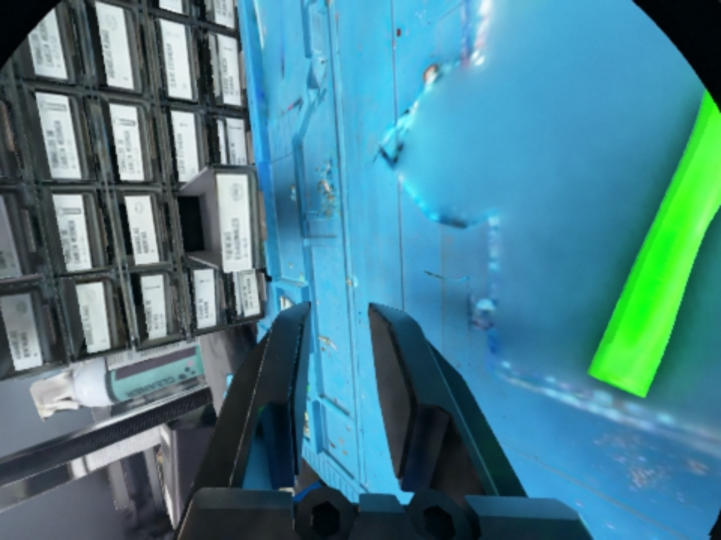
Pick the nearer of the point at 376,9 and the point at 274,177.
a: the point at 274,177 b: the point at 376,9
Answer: b
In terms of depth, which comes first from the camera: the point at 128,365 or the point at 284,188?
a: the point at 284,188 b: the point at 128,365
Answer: a
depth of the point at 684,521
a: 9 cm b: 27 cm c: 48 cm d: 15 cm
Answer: a
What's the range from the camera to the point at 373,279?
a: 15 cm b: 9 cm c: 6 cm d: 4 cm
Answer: a
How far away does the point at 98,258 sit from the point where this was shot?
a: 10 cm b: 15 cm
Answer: b
